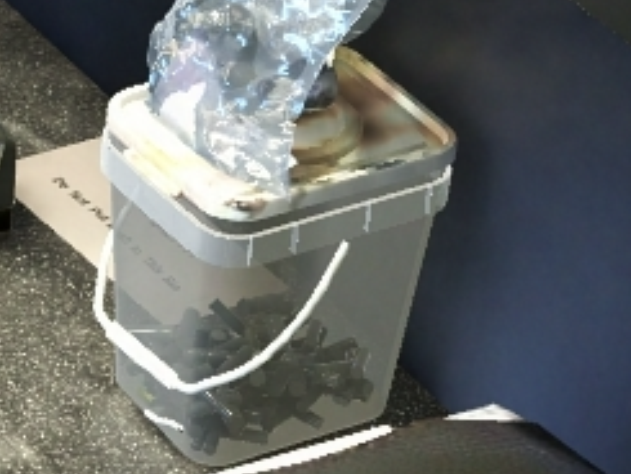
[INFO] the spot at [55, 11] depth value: 3.56 m.
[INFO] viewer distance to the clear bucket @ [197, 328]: 2.98 m.
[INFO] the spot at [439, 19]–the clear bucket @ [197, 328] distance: 0.31 m.
